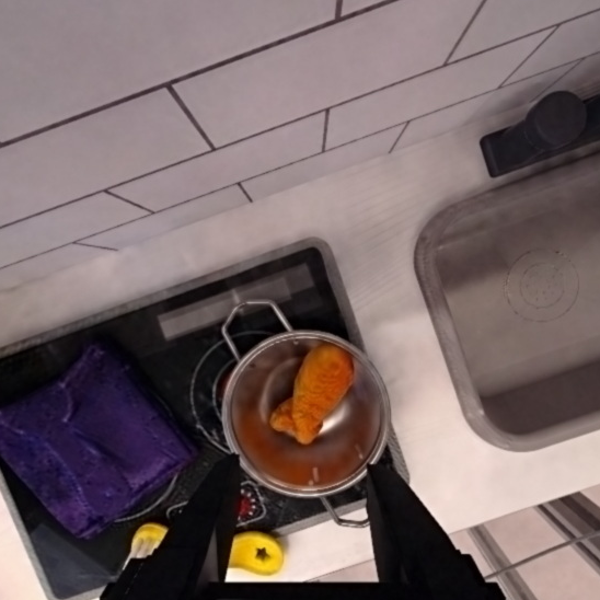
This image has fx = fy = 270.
the orange toy @ (325, 388) depth beyond pixel (239, 122) - 4.8 cm
spatial distance the purple folded cloth @ (78, 460) to the orange toy @ (325, 388) - 17.6 cm
sensor-to-purple folded cloth @ (78, 460) distance - 18.7 cm
which farther pixel (171, 99) vs the yellow dish brush @ (258, 565) - the yellow dish brush @ (258, 565)
